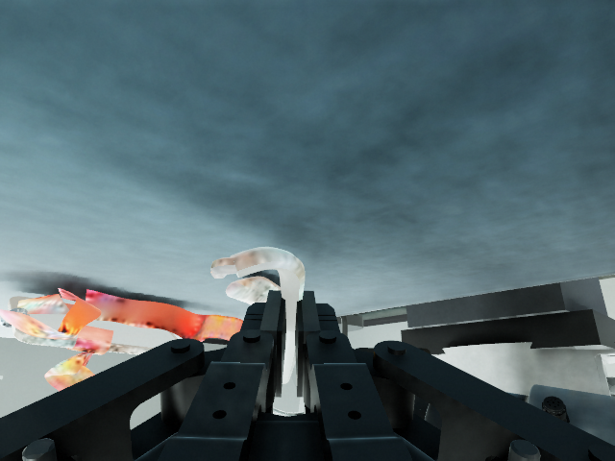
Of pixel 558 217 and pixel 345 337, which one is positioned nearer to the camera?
pixel 345 337

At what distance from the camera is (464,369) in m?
0.364

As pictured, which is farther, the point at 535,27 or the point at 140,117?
the point at 140,117

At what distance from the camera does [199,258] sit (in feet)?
0.623

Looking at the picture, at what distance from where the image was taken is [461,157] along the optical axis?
4.18 inches

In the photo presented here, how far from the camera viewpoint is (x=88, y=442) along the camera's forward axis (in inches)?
3.29

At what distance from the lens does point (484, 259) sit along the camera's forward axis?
0.619 feet

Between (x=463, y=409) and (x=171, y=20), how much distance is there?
0.307 feet

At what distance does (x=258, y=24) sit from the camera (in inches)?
2.67

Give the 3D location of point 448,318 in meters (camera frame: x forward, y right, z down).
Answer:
(0.381, 0.130, 0.081)

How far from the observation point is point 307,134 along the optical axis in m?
0.097

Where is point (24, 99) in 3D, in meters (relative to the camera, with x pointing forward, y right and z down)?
(0.086, -0.059, -0.027)

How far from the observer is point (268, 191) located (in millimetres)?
125

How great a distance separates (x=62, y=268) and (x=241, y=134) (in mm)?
158

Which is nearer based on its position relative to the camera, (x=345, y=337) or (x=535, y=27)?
(x=535, y=27)

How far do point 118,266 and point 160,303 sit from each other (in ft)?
0.273

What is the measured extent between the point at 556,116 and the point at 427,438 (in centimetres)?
8.3

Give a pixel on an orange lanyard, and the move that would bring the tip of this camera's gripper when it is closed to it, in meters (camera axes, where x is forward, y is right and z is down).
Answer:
(77, 330), offset (0.064, -0.115, 0.019)
